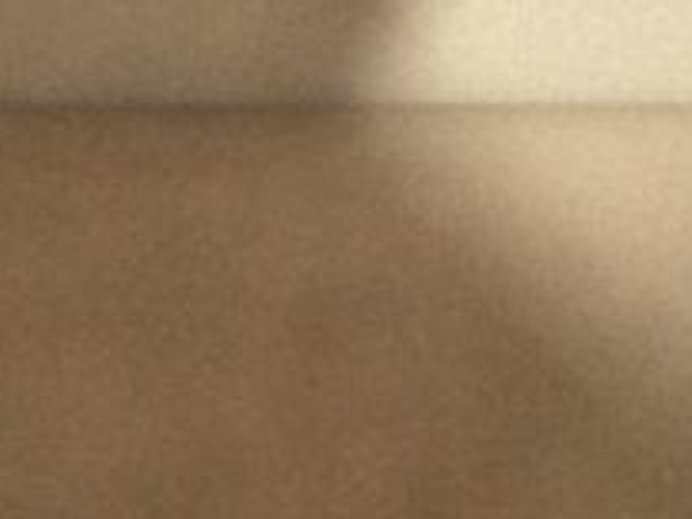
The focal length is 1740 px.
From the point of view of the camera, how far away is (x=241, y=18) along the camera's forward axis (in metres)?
0.18

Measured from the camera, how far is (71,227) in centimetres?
17.9

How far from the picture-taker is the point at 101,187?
0.18m

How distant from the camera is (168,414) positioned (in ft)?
0.56

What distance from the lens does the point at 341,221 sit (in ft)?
0.60

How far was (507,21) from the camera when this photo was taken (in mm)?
188

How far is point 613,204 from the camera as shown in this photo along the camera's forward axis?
0.614ft

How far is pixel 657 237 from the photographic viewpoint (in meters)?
0.19

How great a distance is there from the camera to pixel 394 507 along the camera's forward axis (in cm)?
17.1
